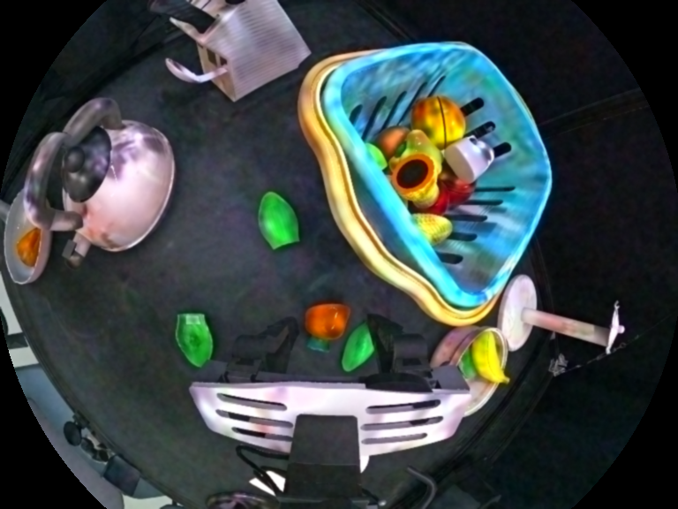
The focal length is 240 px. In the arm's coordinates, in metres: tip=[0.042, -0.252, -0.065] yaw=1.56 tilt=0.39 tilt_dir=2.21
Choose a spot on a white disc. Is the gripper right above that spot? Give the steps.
White disc: pixel (513, 313)
Where the gripper would land: (324, 316)
Error right in the picture ~ 0.314 m
Error up in the picture ~ -0.036 m
Picture right, in the arm's axes = (cos(yaw), sin(yaw)) = (cos(1.56), sin(1.56)) = (0.011, 1.000)
Picture up, in the arm's axes = (-sin(yaw), cos(yaw)) = (-1.000, 0.011)
Move = error right * picture right + error up * picture up = 0.314 * (0.011, 1.000) + (-0.036) * (-1.000, 0.011) = (0.039, 0.314) m
Target = tip + move = (0.042, -0.252) + (0.039, 0.314) = (0.081, 0.062) m
Length of the move = sqrt(0.039**2 + 0.314**2) = 0.316 m
Lined up (within 0.02 m)? 0.316 >= 0.02, so no
